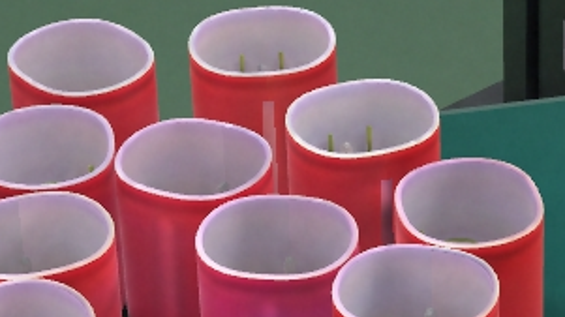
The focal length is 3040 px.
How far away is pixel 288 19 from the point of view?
63.4cm

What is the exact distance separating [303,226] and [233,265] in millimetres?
16

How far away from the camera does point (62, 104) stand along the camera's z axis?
0.609 meters

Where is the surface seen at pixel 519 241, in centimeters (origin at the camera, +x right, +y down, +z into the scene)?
(4.4, 1.5, 56.0)

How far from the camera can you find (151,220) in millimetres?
581

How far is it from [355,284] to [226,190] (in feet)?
0.176

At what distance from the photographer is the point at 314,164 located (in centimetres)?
58.8

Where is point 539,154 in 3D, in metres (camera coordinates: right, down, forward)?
(0.055, -0.001, 0.648)

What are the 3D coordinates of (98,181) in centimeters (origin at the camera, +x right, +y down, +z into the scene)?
(-3.5, 0.4, 58.4)

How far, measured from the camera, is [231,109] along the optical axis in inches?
24.27

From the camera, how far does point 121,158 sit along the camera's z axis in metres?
0.588

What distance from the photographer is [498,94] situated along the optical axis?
4.499 feet

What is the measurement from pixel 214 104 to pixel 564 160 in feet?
0.261

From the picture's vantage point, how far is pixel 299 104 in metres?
0.602

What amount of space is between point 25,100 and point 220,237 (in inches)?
2.56

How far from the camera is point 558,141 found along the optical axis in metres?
0.652
